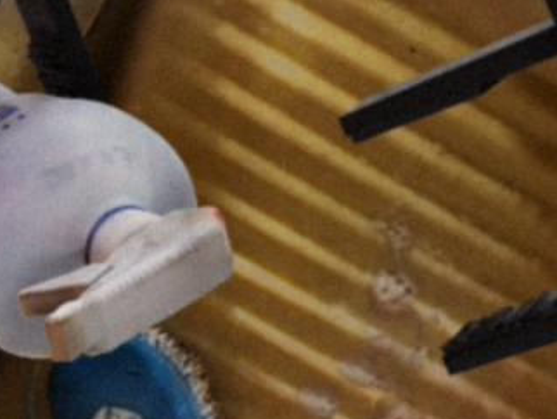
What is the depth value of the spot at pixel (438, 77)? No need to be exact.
1.2 meters
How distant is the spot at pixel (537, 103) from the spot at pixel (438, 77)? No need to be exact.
0.4 meters
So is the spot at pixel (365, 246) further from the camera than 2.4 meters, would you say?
no
